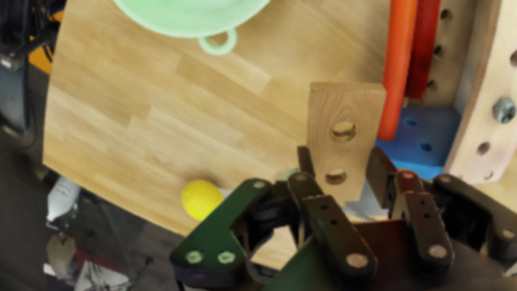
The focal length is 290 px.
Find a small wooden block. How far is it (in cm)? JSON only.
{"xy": [321, 111], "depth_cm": 14.8}
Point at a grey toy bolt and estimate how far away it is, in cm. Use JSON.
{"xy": [508, 109], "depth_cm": 16.4}
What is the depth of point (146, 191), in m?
0.404
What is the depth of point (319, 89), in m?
0.140
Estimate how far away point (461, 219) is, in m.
0.116
